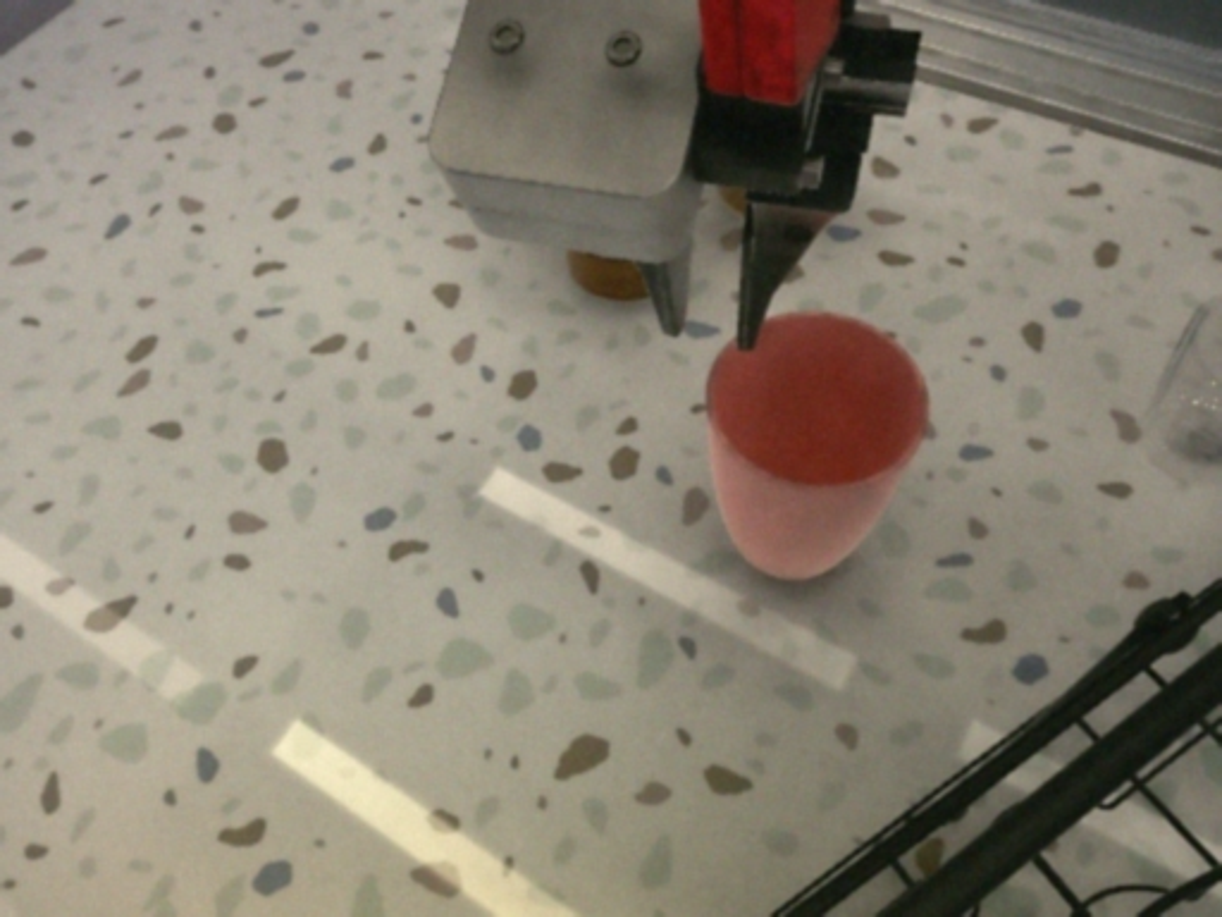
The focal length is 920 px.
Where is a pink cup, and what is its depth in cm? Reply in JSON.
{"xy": [829, 464], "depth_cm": 41.4}
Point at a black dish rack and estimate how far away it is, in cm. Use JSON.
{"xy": [1165, 724], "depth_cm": 10.2}
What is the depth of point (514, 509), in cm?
43.7
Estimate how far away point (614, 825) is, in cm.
36.2
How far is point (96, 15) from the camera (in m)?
0.673
